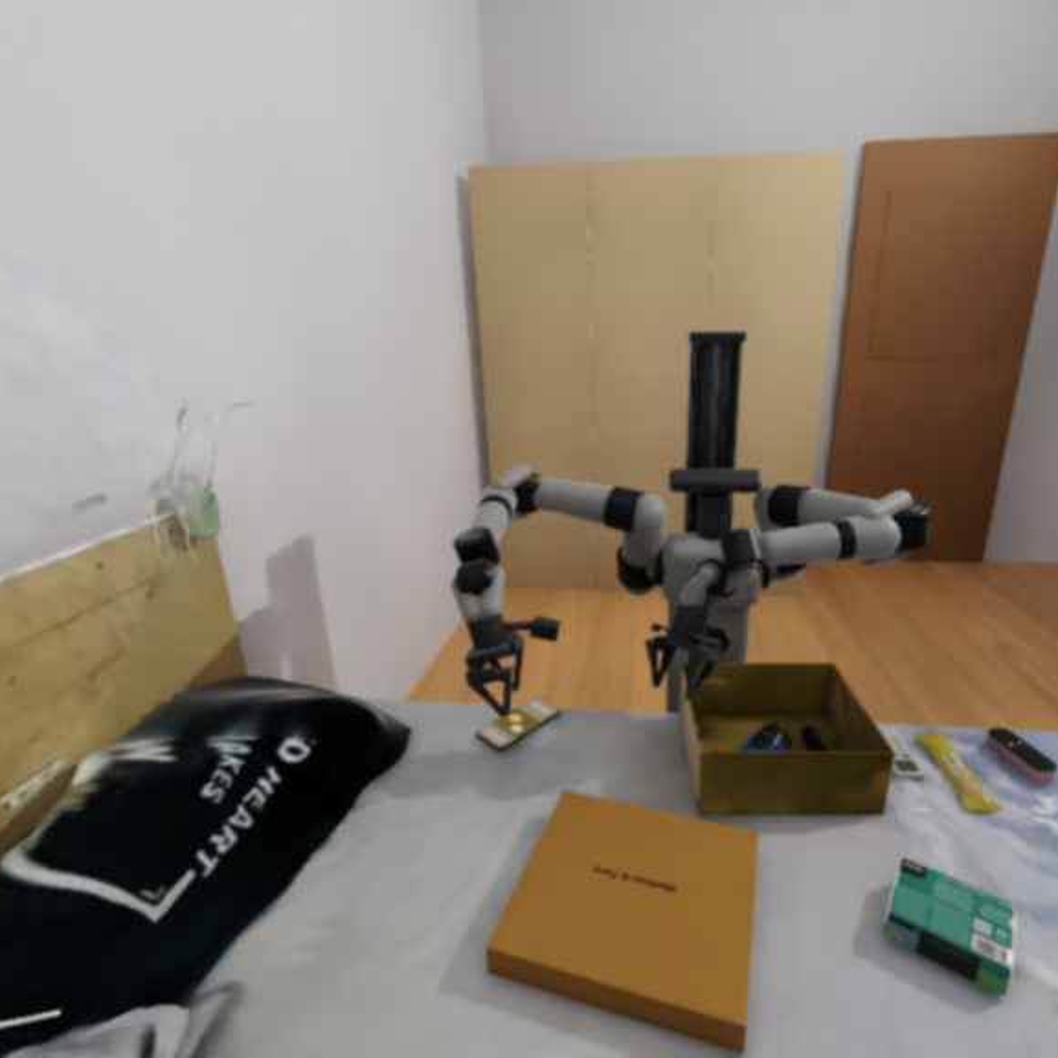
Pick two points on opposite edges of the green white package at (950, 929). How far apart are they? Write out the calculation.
Real span ≈ 10.1 cm
Edge pixels: (935, 962), (971, 887)
Span in pixels = √((971 − 935)² + (962 − 887)²) = 83 px
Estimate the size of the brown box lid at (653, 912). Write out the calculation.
Real span ≈ 28.5 cm
Edge pixels: (523, 871), (751, 943)
Span in pixels = √((751 − 523)² + (943 − 871)²) = 239 px
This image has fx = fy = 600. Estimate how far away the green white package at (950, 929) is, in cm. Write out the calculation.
Distance = focal length × real span / span in pixels = 600 × 10.1 / 83 = 73.0 cm
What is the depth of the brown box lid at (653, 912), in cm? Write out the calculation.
Distance = focal length × real span / span in pixels = 600 × 28.5 / 239 = 71.5 cm
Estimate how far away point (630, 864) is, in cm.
77.5
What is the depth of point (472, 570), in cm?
92.2
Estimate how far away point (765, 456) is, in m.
2.675
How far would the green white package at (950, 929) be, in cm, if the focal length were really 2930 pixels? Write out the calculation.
Distance = focal length × real span / span in pixels = 2930 × 10.1 / 83 = 356.5 cm
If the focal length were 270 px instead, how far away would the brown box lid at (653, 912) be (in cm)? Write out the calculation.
Distance = focal length × real span / span in pixels = 270 × 28.5 / 239 = 32.2 cm
